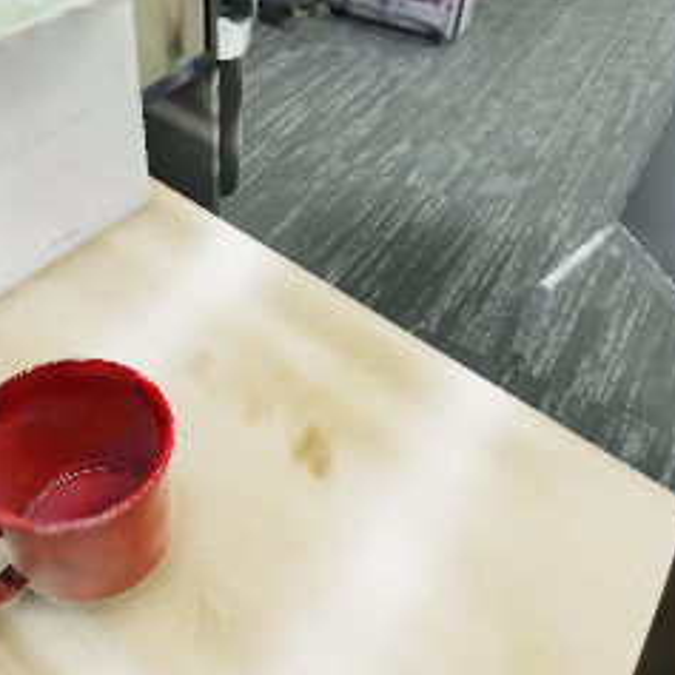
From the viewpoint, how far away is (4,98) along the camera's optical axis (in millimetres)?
381

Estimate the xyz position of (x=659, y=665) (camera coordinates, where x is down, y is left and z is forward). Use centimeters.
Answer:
(0.8, -0.7, 1.7)

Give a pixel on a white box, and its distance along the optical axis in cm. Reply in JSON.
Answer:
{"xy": [29, 75], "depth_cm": 38.9}

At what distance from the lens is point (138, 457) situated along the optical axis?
0.349 metres

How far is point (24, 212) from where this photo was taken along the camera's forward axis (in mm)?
429

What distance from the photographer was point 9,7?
38.4 centimetres

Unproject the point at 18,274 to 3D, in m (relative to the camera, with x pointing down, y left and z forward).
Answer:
(-0.040, 0.212, 0.449)

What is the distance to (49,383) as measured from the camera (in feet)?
1.010

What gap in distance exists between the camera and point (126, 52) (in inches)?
17.46

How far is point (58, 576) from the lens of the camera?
0.286 metres

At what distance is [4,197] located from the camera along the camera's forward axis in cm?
41.1

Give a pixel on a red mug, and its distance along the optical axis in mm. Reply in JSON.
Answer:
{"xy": [75, 536], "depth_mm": 264}
